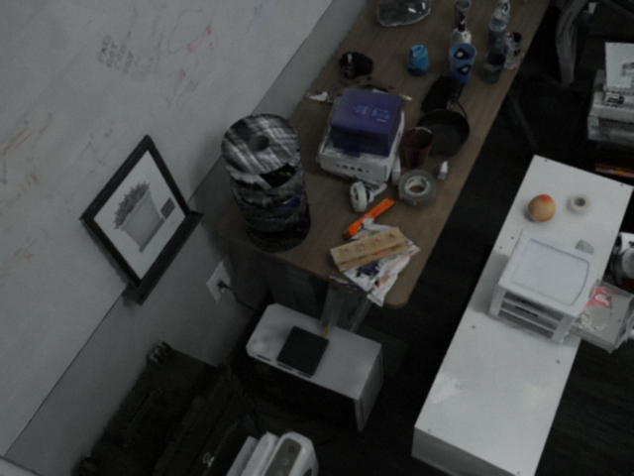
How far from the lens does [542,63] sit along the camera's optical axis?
2.696 m

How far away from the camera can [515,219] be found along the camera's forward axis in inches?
74.51

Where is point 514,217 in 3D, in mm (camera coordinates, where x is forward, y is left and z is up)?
(1896, -569, 58)

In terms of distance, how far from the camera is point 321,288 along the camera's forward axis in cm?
228.4

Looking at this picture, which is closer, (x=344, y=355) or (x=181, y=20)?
(x=181, y=20)

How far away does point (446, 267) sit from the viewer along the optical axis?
2780mm

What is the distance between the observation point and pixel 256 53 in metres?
1.930

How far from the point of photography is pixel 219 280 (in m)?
2.239

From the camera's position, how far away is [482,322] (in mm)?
1743

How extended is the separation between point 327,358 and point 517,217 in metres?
0.773

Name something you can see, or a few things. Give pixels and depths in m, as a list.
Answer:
- wooden block (375, 245): 1.927 m
- purple box (360, 133): 1.906 m
- black pan (449, 136): 2.158 m
- stacked spool (249, 156): 1.680 m
- dark red cup (422, 140): 2.062 m

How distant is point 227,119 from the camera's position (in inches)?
75.66

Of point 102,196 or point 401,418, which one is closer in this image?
point 102,196

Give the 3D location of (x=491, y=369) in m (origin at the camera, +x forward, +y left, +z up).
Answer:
(1.678, -0.445, -0.334)

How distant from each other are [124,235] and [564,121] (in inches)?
89.68

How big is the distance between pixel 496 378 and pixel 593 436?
37.99 inches

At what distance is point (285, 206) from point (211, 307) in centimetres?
63.8

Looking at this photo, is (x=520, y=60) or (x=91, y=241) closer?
(x=91, y=241)
